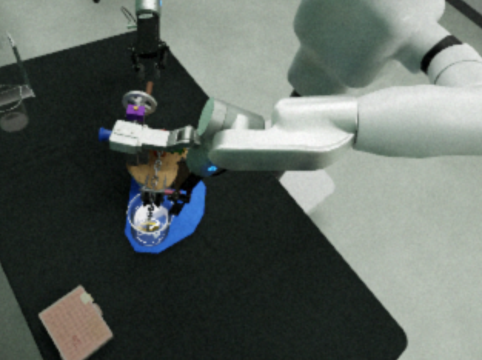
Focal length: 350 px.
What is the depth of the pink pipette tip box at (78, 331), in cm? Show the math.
Real size ≈ 11.8 cm
Edge pixels: (57, 300), (93, 352)
Apparent size = sqrt((93 - 57)^2 + (352 - 300)^2) = 63 px
Depth = focal length * real size / apparent size = 350 * 11.8 / 63 = 65.6 cm
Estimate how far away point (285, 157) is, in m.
0.436
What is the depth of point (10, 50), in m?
1.923
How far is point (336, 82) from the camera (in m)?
0.860
